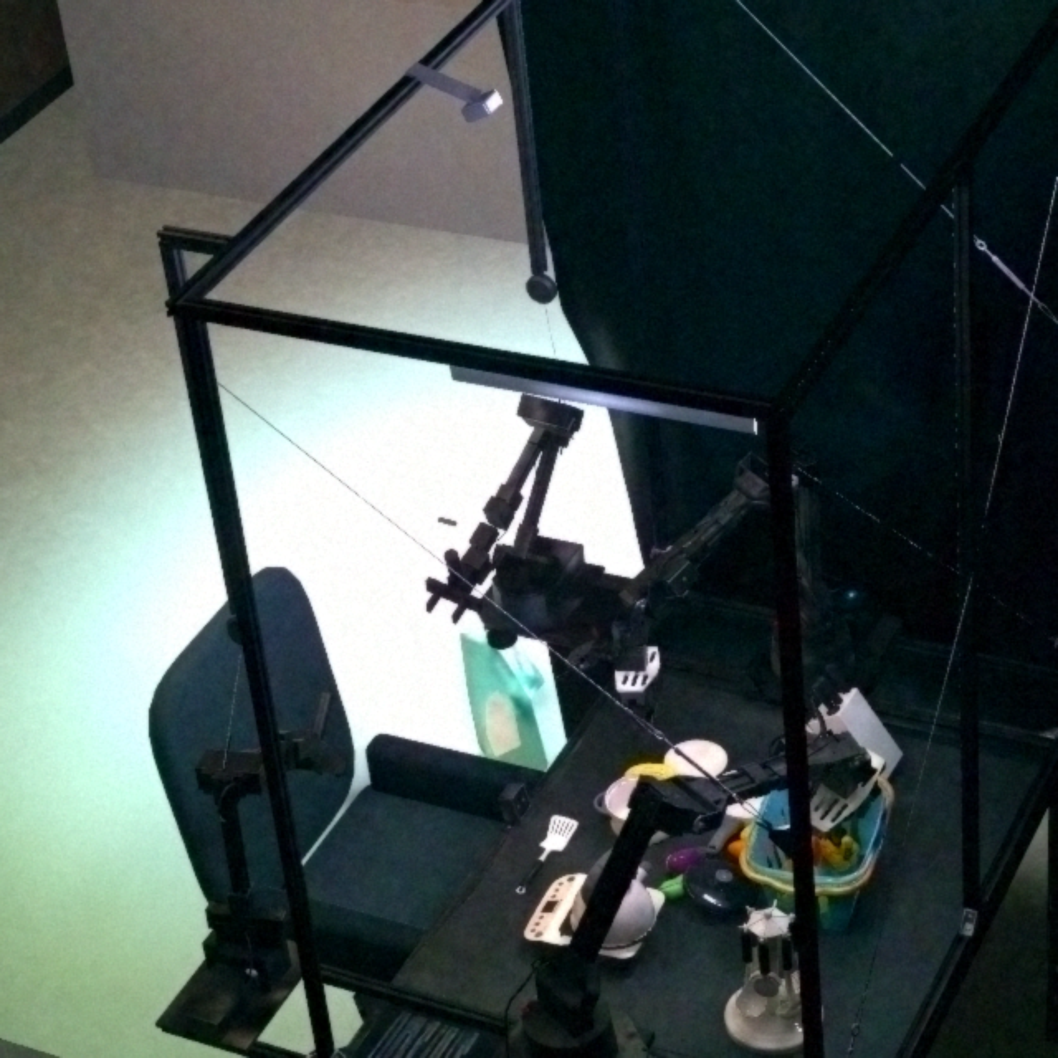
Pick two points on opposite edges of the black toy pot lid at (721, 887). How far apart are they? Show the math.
Real size ≈ 11.3 cm
Opposite edges: (683, 887), (756, 887)
Apparent size = 756 − 683 = 73 px
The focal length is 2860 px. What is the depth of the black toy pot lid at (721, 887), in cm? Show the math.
Distance from the camera = focal length × real size / apparent size = 2860 × 11.3 / 73 = 442.7 cm
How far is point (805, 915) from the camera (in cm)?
344.5
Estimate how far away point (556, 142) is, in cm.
453.2
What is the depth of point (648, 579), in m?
4.38
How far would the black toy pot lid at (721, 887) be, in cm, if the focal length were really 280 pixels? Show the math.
Distance from the camera = focal length × real size / apparent size = 280 × 11.3 / 73 = 43.3 cm
